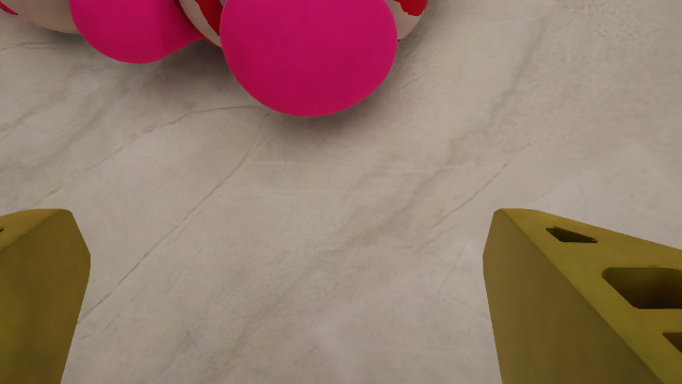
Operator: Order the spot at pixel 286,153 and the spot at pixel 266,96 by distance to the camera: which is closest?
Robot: The spot at pixel 266,96
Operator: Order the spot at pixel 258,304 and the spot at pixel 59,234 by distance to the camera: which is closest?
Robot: The spot at pixel 59,234
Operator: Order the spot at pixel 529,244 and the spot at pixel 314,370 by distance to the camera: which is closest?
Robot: The spot at pixel 529,244
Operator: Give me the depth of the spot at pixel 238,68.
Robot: 146 mm
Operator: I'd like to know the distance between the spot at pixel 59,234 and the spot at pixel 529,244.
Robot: 69 mm
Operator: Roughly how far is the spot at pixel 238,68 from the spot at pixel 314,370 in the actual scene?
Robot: 89 mm
